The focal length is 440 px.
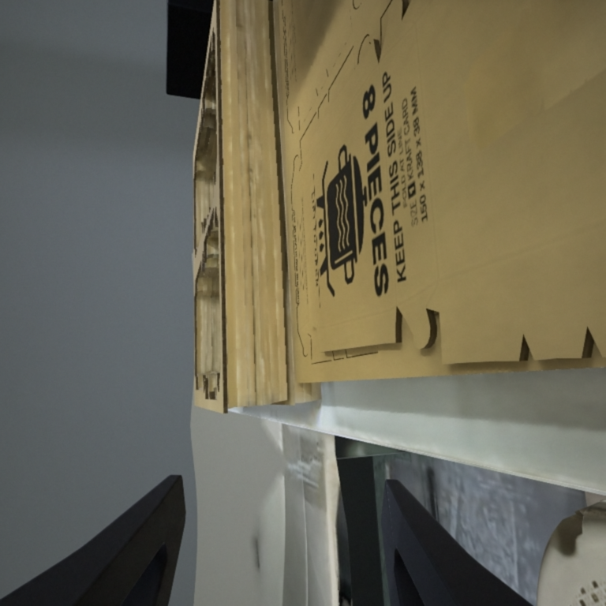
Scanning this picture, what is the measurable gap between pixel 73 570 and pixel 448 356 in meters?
0.18

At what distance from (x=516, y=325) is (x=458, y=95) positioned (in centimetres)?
11.3

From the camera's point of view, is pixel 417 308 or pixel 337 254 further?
pixel 337 254

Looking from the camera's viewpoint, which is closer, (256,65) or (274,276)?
(274,276)

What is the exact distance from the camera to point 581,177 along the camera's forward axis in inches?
5.75

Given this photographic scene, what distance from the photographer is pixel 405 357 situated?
0.849 ft

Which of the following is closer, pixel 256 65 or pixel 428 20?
pixel 428 20

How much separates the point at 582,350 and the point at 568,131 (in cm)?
7.5

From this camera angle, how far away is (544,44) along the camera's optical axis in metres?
0.16

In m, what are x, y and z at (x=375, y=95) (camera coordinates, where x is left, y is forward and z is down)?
(-0.048, 0.289, -0.137)

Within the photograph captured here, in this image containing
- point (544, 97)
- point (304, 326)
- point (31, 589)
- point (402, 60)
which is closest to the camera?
point (31, 589)

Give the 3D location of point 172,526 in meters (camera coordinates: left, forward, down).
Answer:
(0.029, 0.098, 0.050)

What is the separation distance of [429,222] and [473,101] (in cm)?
5.9

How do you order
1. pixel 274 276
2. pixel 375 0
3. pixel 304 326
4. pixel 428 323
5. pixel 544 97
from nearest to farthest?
pixel 544 97 → pixel 428 323 → pixel 375 0 → pixel 304 326 → pixel 274 276

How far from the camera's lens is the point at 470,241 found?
0.20 metres

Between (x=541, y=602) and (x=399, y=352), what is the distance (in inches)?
20.34

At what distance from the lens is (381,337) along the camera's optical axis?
0.28 metres

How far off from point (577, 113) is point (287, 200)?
1.229 ft

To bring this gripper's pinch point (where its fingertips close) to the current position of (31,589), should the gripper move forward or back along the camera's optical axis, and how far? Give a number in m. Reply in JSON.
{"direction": "back", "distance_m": 0.046}

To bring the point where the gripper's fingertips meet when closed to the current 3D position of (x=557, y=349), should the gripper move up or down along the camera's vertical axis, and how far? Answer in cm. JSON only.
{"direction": "up", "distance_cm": 3.1}

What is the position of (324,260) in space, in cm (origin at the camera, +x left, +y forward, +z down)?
(-1.9, 37.6, -3.6)

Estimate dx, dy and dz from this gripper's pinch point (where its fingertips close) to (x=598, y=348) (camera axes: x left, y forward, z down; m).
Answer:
(-0.099, 0.032, -0.033)

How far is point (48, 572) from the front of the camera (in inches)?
2.59

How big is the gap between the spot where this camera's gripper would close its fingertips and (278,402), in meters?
0.39

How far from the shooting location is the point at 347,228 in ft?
1.08

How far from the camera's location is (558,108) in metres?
0.15

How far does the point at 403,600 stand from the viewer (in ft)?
0.29
